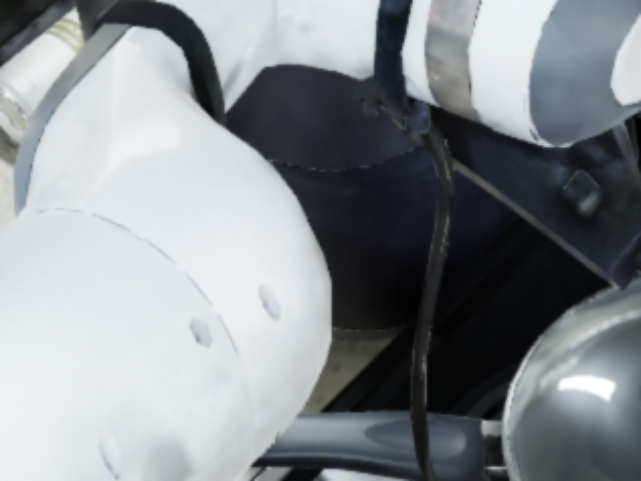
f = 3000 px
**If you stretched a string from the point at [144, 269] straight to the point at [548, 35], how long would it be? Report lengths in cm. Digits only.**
23.1

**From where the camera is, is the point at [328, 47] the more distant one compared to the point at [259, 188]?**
yes

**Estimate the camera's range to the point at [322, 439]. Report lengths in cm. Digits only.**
149.1

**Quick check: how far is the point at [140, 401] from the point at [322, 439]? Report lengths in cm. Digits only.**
60.0

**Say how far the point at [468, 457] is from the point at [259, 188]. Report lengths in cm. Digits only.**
55.4

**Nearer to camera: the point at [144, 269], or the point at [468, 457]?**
point at [144, 269]

